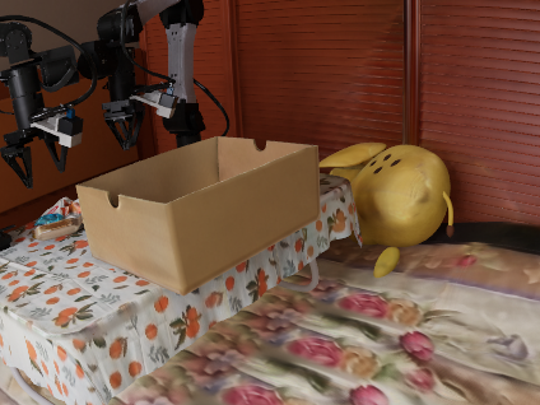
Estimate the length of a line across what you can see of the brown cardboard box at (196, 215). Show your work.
True size ~ 38.9 cm
Opposite edges: (90, 251), (319, 175)
Size in pixels = sqrt((319 - 90)**2 + (251 - 175)**2) = 241 px
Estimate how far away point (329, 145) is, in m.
1.637
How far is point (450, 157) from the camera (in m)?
1.386
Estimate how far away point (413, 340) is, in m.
1.051
